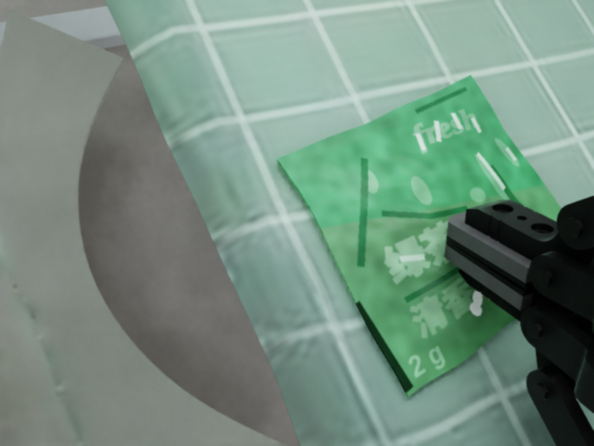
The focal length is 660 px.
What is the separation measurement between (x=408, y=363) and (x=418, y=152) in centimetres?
7.7

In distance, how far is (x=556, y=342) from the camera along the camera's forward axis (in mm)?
182

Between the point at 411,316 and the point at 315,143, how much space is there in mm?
68

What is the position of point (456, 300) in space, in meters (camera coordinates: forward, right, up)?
(0.222, 0.053, -0.026)

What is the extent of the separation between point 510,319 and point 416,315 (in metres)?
0.037

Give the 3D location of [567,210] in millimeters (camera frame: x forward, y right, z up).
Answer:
(169, 69, 3)

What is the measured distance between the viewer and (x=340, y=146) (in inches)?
9.22

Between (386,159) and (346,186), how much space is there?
2.0cm

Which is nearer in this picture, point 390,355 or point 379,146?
point 390,355

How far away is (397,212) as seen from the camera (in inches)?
8.89

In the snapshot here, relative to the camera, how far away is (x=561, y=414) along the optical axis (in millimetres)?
187

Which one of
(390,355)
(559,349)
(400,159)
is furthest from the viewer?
(400,159)

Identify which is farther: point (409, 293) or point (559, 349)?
point (409, 293)

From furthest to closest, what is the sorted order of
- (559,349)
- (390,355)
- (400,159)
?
(400,159) → (390,355) → (559,349)

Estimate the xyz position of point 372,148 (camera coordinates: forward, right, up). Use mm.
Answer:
(237, 27, 27)

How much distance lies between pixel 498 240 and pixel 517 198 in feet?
0.177

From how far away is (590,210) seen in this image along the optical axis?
6.39 inches

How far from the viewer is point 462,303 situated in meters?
0.222

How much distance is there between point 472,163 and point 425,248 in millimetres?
44

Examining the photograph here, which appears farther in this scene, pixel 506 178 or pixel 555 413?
pixel 506 178

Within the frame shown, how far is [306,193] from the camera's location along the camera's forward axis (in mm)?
221

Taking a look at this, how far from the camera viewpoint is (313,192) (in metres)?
0.223

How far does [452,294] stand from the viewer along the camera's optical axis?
0.221 meters
